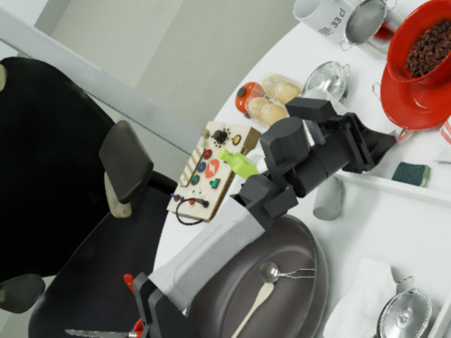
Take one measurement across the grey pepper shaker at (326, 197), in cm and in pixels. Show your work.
Real span ≈ 3.9 cm
Edge pixels: (316, 197), (339, 198)
Span in the image = √((339 − 316)² + (198 − 197)²) = 23 px
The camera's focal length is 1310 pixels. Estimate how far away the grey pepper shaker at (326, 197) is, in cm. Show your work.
Depth = focal length × real span / span in the image = 1310 × 3.9 / 23 = 222.1 cm
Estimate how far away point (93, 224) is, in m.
3.255
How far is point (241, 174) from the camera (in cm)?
232.3
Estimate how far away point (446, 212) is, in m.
2.000
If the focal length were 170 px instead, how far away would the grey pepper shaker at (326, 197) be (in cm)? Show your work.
Depth = focal length × real span / span in the image = 170 × 3.9 / 23 = 28.8 cm
